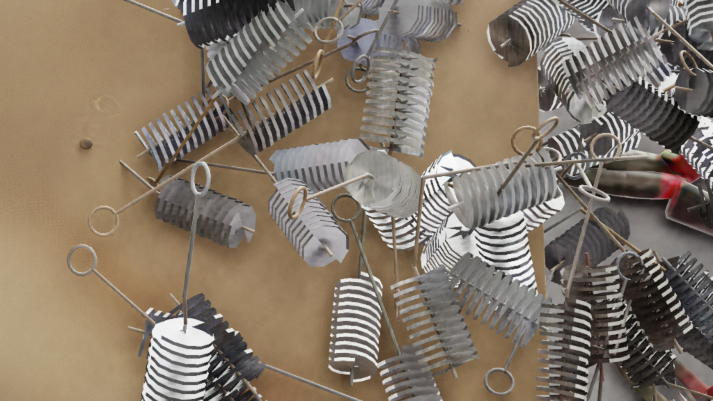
Is the striped ribbed cylinder at pixel (352,335) less than 200 centimeters away from where the picture was taken?
Options: No | Yes
Yes
Need depth of the spot at (381,246) from the camera.
Options: 19.3 centimeters | 40.7 centimeters | 86.1 centimeters | 9.1 centimeters
86.1 centimeters
Say the depth of the spot at (363,267).
Options: 159.0 centimeters | 85.5 centimeters | 46.0 centimeters
85.5 centimeters
Quick one: depth of the spot at (618,182)?
Options: 9.5 centimeters | 43.2 centimeters | 20.2 centimeters | 92.3 centimeters
92.3 centimeters
what is distance between the striped ribbed cylinder at pixel (352,335) and the spot at (618,182)
Options: 16.8 centimeters | 10.3 centimeters | 3.9 centimeters | 6.4 centimeters
16.8 centimeters
If I'm looking through this camera, how far away is the spot at (168,44)?
Options: 90.1 centimeters | 197.1 centimeters
90.1 centimeters
